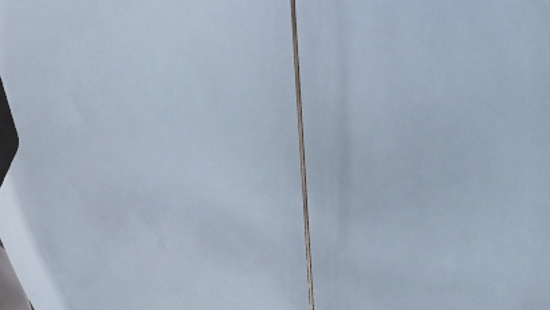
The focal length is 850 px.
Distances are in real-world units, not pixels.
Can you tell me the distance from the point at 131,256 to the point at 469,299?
0.338 ft

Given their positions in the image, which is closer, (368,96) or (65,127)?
(368,96)

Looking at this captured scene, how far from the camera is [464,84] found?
200 millimetres

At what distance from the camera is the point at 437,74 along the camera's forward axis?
0.204 m

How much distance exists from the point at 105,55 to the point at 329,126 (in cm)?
7.1

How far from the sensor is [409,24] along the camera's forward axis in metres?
0.204

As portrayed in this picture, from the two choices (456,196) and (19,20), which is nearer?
(456,196)

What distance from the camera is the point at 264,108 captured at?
0.243 metres

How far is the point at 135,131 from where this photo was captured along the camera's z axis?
0.260 m

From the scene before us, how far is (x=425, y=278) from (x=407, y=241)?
1.0 centimetres

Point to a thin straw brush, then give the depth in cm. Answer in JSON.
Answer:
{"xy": [301, 140], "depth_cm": 21.0}

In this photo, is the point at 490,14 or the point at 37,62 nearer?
the point at 490,14

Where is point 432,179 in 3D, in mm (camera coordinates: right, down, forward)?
(40, 6, 215)

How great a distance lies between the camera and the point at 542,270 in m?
0.195

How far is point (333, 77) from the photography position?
8.83 inches

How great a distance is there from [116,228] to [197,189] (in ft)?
0.089

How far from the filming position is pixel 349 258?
239 mm

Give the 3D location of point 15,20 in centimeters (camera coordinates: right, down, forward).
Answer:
(-7.1, -3.7, 23.3)
